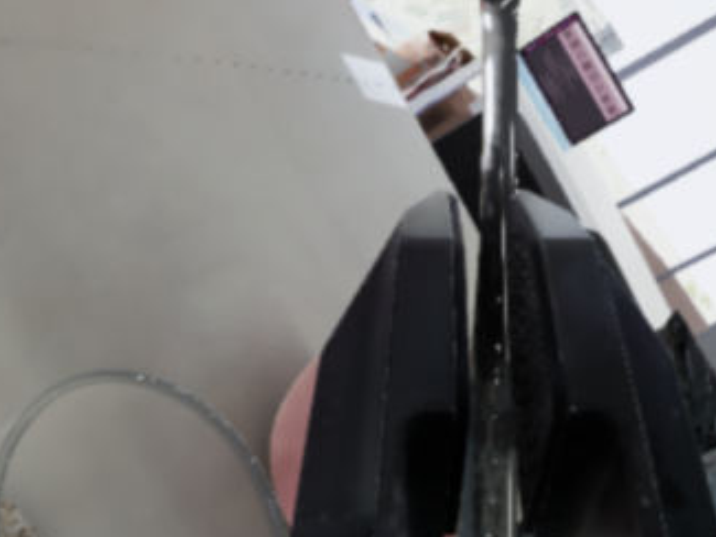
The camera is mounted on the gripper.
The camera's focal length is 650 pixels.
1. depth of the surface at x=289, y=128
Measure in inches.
18.5 in
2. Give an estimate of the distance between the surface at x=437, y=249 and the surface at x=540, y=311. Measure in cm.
1.4 cm
